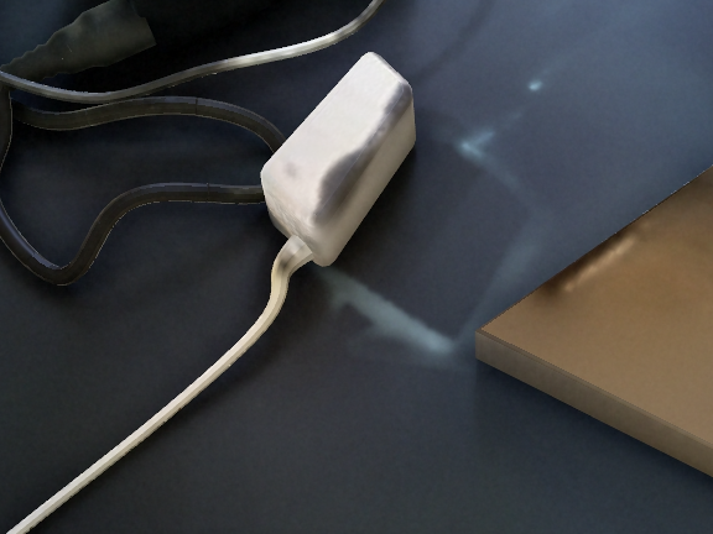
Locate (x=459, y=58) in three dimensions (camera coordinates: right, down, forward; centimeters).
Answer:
(3.5, -7.0, 61.9)

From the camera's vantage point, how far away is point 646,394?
53.7 centimetres

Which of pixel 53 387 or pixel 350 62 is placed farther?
pixel 350 62

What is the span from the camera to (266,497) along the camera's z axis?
55.3 centimetres

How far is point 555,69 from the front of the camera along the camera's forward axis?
61.4cm

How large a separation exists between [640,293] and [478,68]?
0.354ft

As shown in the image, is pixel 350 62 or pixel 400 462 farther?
pixel 350 62

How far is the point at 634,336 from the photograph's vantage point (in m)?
0.545

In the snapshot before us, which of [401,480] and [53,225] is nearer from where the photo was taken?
[401,480]

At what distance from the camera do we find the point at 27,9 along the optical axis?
2.101ft

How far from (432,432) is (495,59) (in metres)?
0.135

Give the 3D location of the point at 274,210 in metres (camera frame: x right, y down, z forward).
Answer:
(-0.026, -0.018, 0.582)

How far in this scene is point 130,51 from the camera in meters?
0.609

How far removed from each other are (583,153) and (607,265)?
5.6cm

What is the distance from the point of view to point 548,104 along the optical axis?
608mm

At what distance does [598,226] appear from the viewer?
58.7 centimetres

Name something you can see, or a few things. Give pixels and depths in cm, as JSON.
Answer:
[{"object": "white plug adapter", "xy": [370, 127], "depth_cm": 57.5}, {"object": "black power cable", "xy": [146, 88], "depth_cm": 59.4}]
